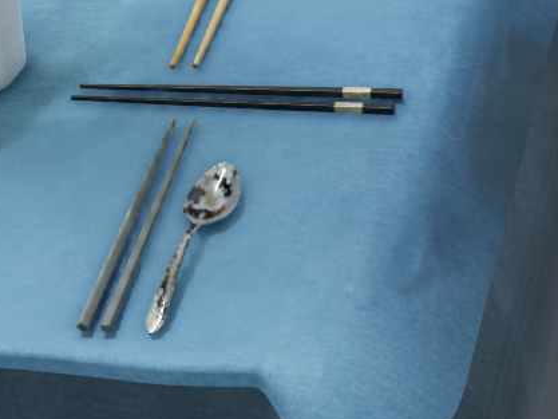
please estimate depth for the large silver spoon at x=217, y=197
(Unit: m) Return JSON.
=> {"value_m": 2.02}
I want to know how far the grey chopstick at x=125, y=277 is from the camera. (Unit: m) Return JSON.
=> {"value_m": 1.95}
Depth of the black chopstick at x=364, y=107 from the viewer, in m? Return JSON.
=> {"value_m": 2.09}
